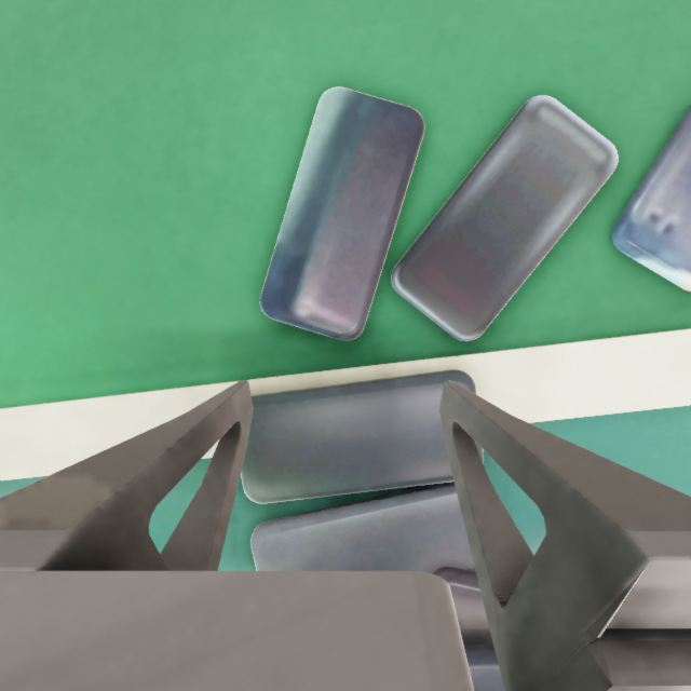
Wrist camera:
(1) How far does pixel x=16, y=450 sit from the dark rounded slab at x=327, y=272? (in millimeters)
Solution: 184 millimeters
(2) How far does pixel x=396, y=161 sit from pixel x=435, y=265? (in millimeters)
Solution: 54 millimeters
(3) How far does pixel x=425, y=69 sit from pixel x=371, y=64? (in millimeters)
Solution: 27 millimeters
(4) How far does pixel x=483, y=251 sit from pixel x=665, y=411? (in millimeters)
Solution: 120 millimeters
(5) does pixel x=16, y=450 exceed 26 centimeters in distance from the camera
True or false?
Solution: false
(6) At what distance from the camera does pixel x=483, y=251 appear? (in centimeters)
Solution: 16.2 centimeters
